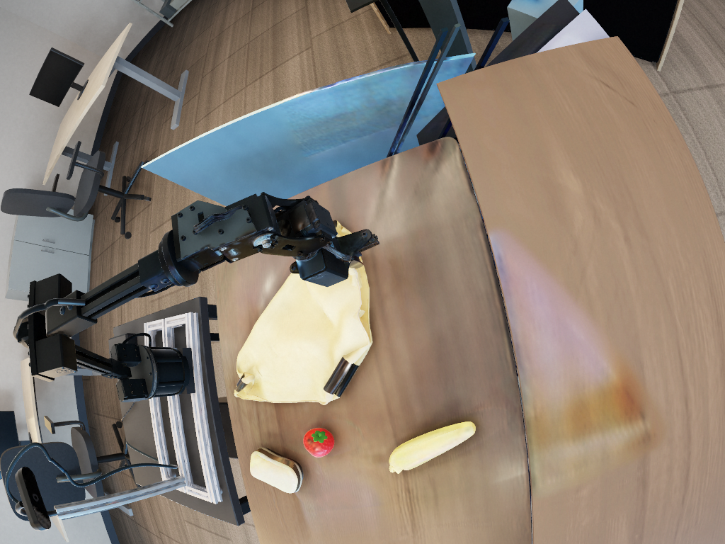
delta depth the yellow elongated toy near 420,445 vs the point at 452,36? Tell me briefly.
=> Roughly 8.4 cm farther from the camera.
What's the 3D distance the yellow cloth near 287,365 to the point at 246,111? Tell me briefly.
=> 178.8 cm or so.
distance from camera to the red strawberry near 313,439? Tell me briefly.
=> Looks like 37.3 cm.
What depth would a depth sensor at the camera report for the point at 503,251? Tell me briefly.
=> About 24.6 cm from the camera.
